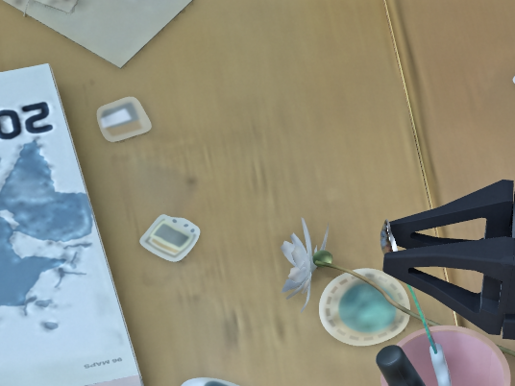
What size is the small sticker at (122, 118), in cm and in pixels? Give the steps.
True size ≈ 3.4 cm
Edges: (100, 126), (144, 111)
Apparent size = sqrt((144 - 100)^2 + (126 - 111)^2) = 46 px
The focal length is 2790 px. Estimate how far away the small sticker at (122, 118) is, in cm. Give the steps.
Depth = focal length * true size / apparent size = 2790 * 3.4 / 46 = 206.2 cm
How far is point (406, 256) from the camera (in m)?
1.628
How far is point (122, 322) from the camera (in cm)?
182.5
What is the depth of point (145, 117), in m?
1.968
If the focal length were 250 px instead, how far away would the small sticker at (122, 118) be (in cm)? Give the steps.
Depth = focal length * true size / apparent size = 250 * 3.4 / 46 = 18.5 cm
